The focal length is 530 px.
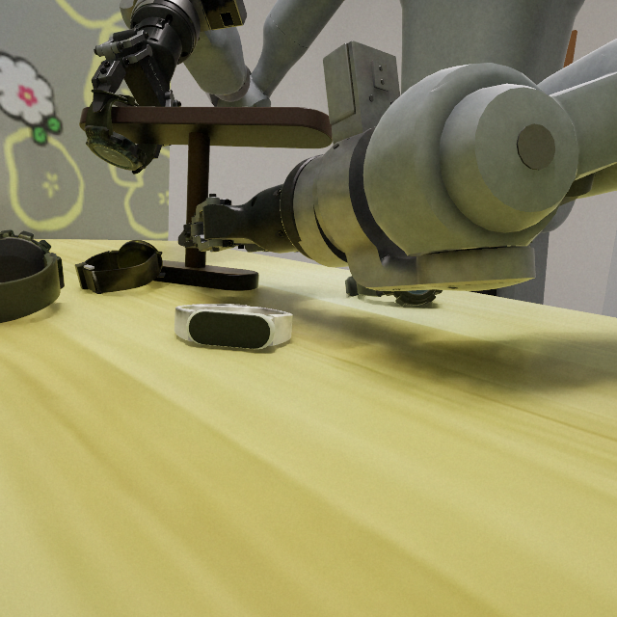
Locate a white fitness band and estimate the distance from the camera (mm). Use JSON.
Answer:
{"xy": [225, 319], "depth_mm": 274}

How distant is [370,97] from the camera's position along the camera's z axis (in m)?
0.303

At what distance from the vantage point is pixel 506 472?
0.161 m

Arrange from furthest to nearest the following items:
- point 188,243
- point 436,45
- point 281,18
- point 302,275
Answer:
1. point 281,18
2. point 436,45
3. point 302,275
4. point 188,243

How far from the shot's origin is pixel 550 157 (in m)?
0.220

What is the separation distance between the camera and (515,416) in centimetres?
20.9

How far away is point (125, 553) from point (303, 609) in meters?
0.040

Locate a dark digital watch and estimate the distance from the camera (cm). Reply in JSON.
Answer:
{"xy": [115, 146], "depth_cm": 46.6}

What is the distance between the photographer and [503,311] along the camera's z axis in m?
0.455

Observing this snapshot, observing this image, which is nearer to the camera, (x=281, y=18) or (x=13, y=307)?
(x=13, y=307)

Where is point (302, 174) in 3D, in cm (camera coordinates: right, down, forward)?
(-0.4, -8.4, 32.8)

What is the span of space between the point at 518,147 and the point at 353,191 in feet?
0.307

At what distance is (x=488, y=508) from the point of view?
0.461ft

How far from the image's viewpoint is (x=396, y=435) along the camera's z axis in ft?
0.602

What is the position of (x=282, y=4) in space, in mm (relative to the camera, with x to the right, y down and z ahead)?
(-42, -502, 870)

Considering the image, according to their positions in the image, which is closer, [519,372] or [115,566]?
[115,566]

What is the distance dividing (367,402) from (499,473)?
64mm

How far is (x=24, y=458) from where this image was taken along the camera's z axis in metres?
0.150

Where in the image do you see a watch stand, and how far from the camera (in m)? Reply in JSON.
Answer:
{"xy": [162, 131], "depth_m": 0.474}

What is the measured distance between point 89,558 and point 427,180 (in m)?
0.186
